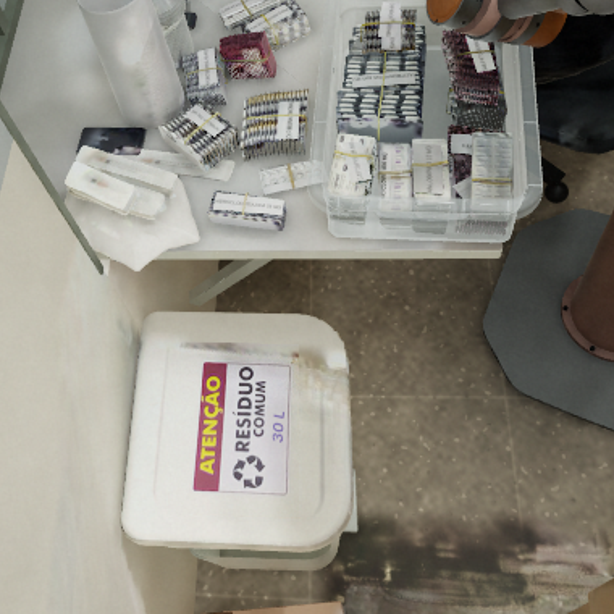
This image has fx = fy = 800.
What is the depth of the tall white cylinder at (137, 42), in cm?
105.9
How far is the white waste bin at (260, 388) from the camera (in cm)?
114.1
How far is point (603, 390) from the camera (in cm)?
159.8
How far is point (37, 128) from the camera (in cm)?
121.3
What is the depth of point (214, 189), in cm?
109.8
